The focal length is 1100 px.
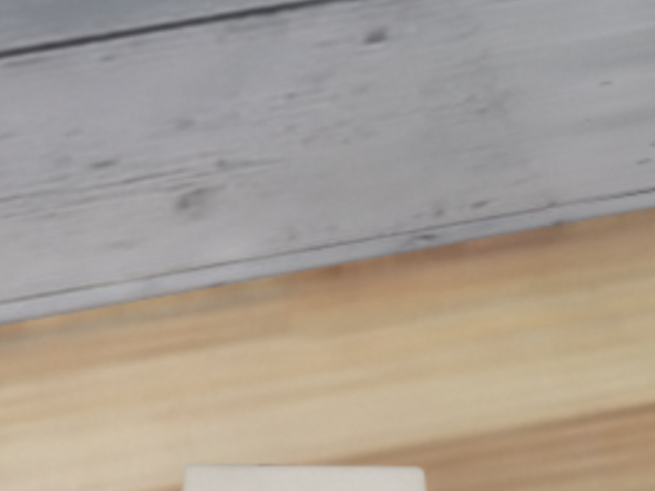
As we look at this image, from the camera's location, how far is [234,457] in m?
0.263

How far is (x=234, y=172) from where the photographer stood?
221 mm

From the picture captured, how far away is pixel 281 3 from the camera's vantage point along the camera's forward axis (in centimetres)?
17.1

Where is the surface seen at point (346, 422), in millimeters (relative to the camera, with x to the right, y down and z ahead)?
(4, 42, 268)

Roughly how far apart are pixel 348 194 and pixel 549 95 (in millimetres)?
49

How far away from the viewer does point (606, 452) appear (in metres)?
0.269

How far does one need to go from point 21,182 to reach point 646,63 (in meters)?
0.122

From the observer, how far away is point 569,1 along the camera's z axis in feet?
0.623

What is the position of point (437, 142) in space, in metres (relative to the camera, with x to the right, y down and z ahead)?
(0.022, -0.021, 0.230)

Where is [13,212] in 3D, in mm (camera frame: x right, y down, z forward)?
(-63, -7, 216)

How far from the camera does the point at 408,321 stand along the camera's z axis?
10.95 inches

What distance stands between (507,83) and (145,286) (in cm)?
10.5

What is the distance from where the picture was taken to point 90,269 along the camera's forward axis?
0.823ft

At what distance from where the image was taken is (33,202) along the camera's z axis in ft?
0.701

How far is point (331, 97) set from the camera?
0.202m
